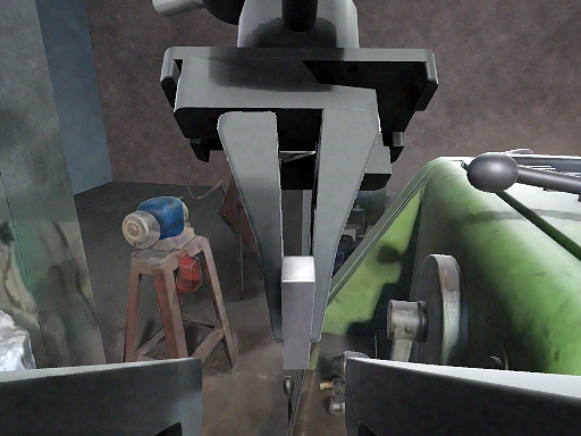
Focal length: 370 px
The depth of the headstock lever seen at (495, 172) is twelve inches.
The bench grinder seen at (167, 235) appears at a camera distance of fifty-two inches.
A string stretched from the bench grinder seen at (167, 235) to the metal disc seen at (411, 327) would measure forty-two inches.
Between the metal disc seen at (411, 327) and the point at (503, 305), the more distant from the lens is the metal disc seen at (411, 327).
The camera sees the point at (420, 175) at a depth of thirty inches.
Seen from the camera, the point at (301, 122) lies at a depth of five inches.
